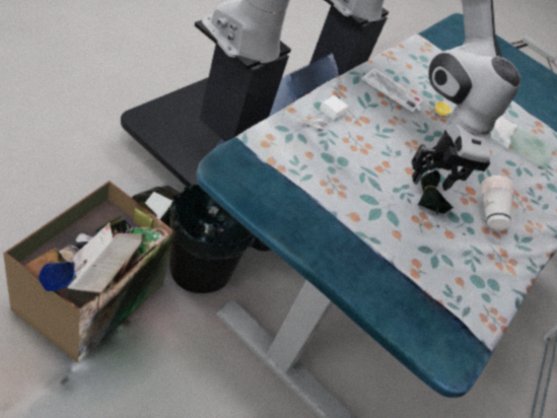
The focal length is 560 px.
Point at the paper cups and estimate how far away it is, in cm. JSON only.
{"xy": [487, 186], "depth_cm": 133.4}
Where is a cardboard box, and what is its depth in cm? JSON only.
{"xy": [95, 277], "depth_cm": 134.6}
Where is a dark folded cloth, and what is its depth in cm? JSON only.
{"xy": [428, 200], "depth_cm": 126.9}
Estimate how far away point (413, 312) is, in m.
1.07
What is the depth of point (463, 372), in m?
1.02
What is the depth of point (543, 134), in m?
1.68
